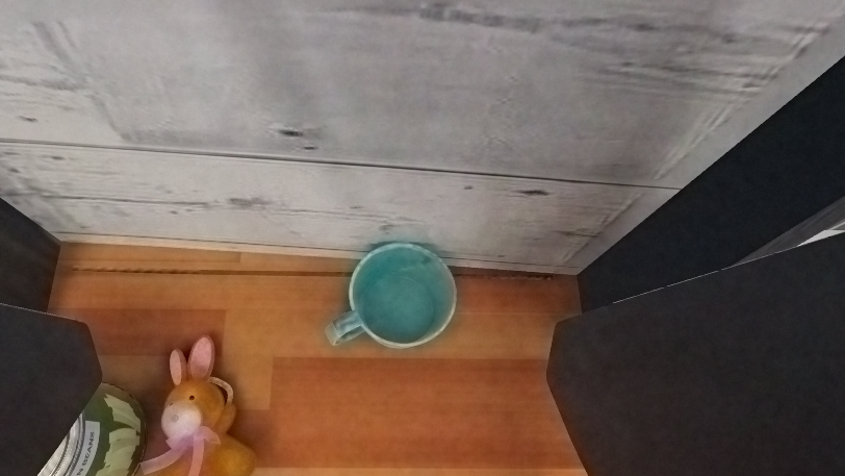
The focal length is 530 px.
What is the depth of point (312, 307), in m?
0.328
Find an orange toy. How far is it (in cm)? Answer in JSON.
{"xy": [210, 453], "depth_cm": 27.2}
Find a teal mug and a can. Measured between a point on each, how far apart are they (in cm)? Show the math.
Teal mug: pixel (408, 289), depth: about 33.0 cm
Can: pixel (113, 455), depth: about 25.9 cm
Gap in the image plane: about 16.5 cm
Depth gap = 33.0 - 25.9 = 7.1 cm
Distance = sqrt(gap in the image plane^2 + depth gap^2) = sqrt(16.5^2 + 7.1^2) = 18.0 cm
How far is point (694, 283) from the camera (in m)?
0.049
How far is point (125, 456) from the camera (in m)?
0.272
